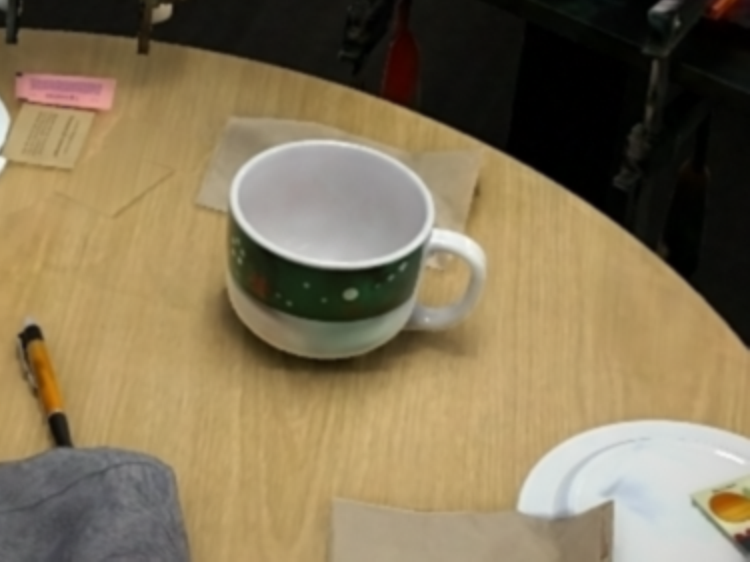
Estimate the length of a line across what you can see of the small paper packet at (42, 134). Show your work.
Physical size ≈ 4.6 cm
Edges: (10, 130), (83, 140)
Apparent size = sqrt((83 - 10)^2 + (140 - 130)^2) = 74 px
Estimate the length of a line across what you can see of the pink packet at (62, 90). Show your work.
Physical size ≈ 6.2 cm
Edges: (16, 88), (113, 94)
Apparent size = sqrt((113 - 16)^2 + (94 - 88)^2) = 97 px
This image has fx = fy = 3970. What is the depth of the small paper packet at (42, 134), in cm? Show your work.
Distance = focal length * physical size / apparent size = 3970 * 4.6 / 74 = 246.8 cm
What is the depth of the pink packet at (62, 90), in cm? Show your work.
Distance = focal length * physical size / apparent size = 3970 * 6.2 / 97 = 253.8 cm
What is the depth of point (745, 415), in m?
2.32
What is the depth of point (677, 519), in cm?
222.2
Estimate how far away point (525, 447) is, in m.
2.28
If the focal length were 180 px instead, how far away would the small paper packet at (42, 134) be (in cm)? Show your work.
Distance = focal length * physical size / apparent size = 180 * 4.6 / 74 = 11.2 cm
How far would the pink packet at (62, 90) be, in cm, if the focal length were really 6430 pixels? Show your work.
Distance = focal length * physical size / apparent size = 6430 * 6.2 / 97 = 411.0 cm
